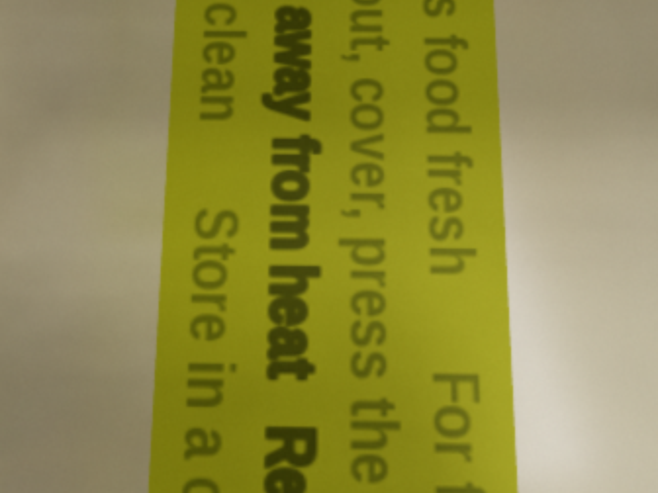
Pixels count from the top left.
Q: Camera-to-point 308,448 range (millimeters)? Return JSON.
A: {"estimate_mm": 71}
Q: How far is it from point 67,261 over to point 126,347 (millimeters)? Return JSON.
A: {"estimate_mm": 9}
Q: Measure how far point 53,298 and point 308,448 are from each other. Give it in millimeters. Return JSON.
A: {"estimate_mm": 24}
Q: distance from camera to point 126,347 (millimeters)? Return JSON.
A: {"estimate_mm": 73}
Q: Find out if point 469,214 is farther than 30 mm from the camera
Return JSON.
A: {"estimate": true}
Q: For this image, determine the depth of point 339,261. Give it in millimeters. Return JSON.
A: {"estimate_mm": 75}
